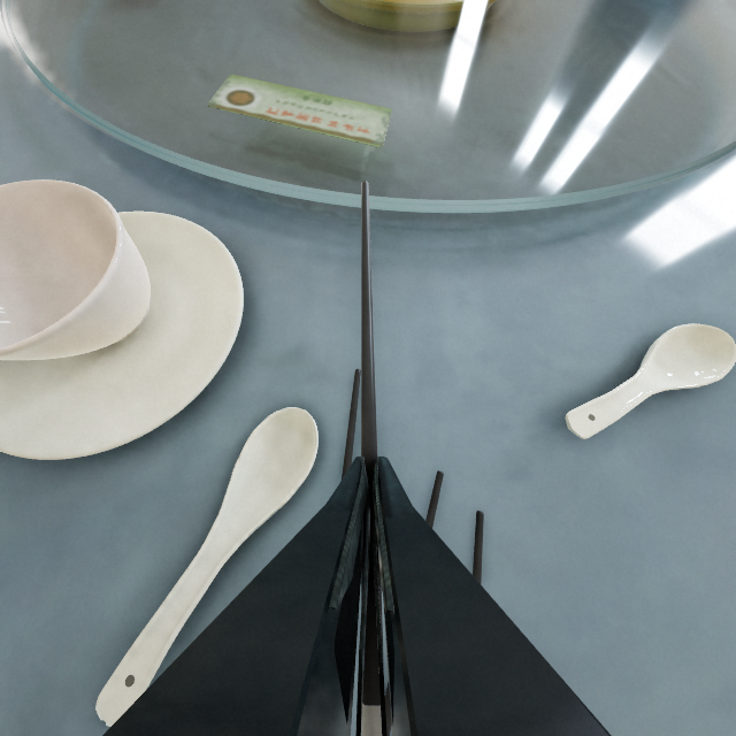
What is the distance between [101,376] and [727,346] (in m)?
0.441

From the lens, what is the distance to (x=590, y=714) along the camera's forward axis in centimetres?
2.3

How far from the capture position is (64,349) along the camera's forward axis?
4.86 inches

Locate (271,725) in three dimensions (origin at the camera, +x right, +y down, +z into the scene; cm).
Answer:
(-1.0, 3.6, 2.3)

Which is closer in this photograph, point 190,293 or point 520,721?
point 520,721

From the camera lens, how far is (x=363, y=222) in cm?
13.2

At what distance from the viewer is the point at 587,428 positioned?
13.9 cm

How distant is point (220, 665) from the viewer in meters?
0.028

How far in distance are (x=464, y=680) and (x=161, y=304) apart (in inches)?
9.38

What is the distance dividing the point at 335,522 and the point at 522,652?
3.7 cm

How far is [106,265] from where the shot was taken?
167 millimetres

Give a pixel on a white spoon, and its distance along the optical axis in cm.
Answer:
[290,437], 14.9 cm

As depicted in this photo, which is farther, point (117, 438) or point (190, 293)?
point (190, 293)

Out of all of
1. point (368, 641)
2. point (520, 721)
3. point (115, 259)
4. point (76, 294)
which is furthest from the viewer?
point (76, 294)

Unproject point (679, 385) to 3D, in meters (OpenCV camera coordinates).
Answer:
(0.210, 0.012, 0.156)

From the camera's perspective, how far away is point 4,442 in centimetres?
13.1

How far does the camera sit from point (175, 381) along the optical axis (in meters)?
0.151

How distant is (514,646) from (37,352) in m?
0.208
